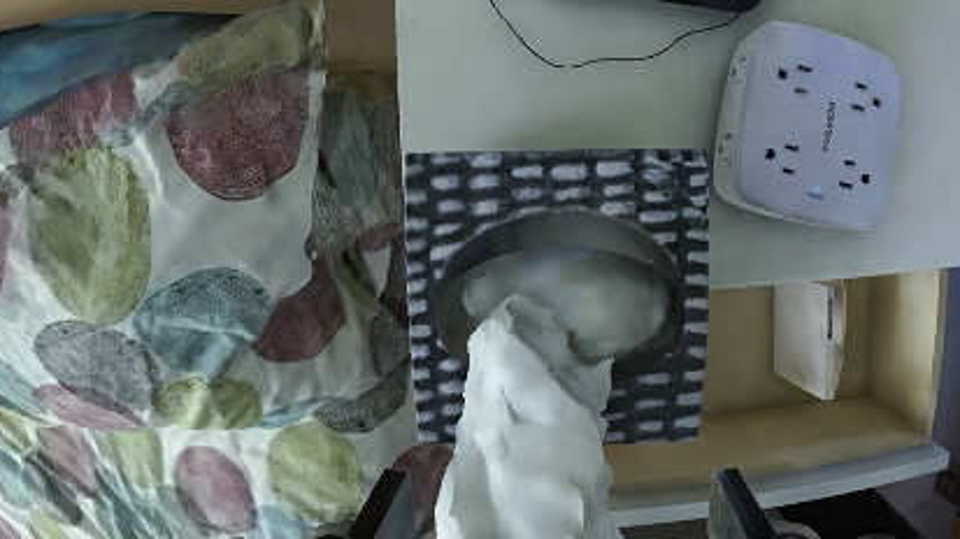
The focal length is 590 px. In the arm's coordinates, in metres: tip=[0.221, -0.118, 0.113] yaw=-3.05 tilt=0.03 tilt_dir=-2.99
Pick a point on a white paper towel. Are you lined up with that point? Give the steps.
White paper towel: at (524, 396)
Going straight down, the gripper lands at: (558, 451)
Error right in the picture ≈ -0.011 m
Error up in the picture ≈ 0.022 m
Picture right, in the arm's axes = (cos(yaw), sin(yaw)) = (cos(-3.05), sin(-3.05)) = (-0.996, -0.091)
Picture up, in the arm's axes = (-sin(yaw), cos(yaw)) = (0.091, -0.996)
Move = error right × picture right + error up × picture up = -0.011 × (-0.996, -0.091) + 0.022 × (0.091, -0.996) = (0.013, -0.021) m
Goal = tip + move = (0.221, -0.118) + (0.013, -0.021) = (0.234, -0.139) m
Distance to move = √(0.013² + (-0.021)²) = 0.025 m
Lined up (within 0.02 m)? 0.025 ≥ 0.02, so no
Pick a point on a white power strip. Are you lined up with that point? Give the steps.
White power strip: at (819, 142)
Going straight down, the gripper lands at: (558, 451)
Error right in the picture ≈ 0.147 m
Error up in the picture ≈ 0.110 m
Picture right, in the arm's axes = (cos(yaw), sin(yaw)) = (cos(-3.05), sin(-3.05)) = (-0.996, -0.091)
Picture up, in the arm's axes = (-sin(yaw), cos(yaw)) = (0.091, -0.996)
Move = error right × picture right + error up × picture up = 0.147 × (-0.996, -0.091) + 0.110 × (0.091, -0.996) = (-0.136, -0.123) m
Goal = tip + move = (0.221, -0.118) + (-0.136, -0.123) = (0.085, -0.241) m
Distance to move = √((-0.136)² + (-0.123)²) = 0.183 m
Lined up (within 0.02 m)? 0.183 ≥ 0.02, so no
